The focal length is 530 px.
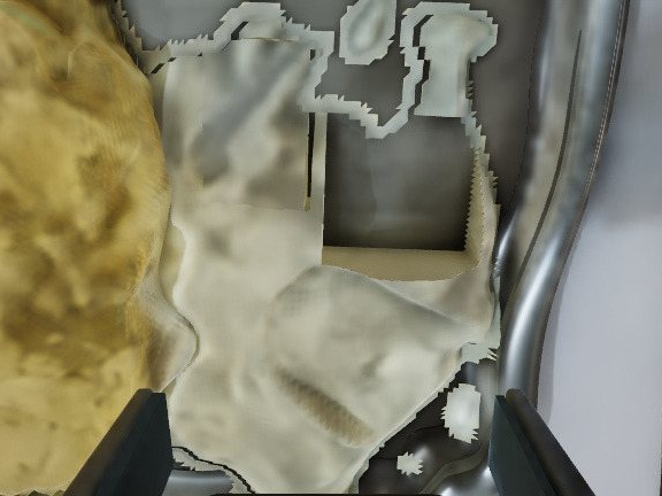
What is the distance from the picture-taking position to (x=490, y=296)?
9.38 inches

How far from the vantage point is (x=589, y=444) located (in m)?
0.273

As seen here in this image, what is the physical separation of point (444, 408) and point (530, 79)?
0.160 m

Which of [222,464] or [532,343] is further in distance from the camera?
[222,464]

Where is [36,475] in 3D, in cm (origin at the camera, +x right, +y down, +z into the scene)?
(-12.6, 9.7, 22.4)

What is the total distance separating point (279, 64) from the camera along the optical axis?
21.1 cm

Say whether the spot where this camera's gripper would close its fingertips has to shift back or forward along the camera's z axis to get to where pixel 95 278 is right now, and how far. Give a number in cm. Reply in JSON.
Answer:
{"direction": "forward", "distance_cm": 7.0}

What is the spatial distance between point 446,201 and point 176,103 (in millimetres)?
123

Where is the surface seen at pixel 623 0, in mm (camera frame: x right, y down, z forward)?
(108, -91, 194)

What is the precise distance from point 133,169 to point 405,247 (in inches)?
4.78

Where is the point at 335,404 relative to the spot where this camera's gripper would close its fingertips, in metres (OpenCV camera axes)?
(0.002, 0.026, 0.106)

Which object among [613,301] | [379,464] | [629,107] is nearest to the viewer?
[629,107]

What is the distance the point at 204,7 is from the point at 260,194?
81mm

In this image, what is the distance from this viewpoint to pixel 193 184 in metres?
0.216

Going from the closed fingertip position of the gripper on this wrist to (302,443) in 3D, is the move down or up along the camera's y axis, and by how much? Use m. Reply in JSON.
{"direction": "down", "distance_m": 0.042}

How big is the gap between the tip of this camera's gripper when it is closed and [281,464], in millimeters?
126

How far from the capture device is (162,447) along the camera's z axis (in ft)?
0.401

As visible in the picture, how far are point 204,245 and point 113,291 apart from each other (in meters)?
0.042

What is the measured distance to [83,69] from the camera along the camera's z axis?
19.3cm

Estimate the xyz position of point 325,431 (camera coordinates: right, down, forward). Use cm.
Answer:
(-0.2, 7.8, 22.4)

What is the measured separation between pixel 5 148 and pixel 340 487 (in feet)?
0.677

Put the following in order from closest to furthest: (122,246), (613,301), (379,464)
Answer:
(122,246) < (613,301) < (379,464)

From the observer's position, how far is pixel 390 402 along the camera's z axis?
236mm

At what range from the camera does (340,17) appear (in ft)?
0.711

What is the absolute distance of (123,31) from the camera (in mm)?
217

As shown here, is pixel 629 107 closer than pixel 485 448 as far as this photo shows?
Yes
